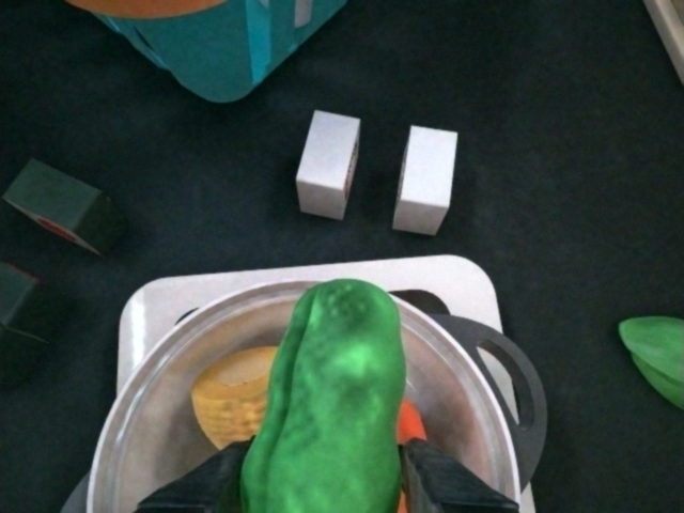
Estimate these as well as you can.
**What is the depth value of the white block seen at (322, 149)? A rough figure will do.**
approx. 0.24 m

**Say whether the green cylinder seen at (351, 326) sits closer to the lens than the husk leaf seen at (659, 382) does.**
yep

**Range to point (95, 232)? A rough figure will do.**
approx. 0.24 m

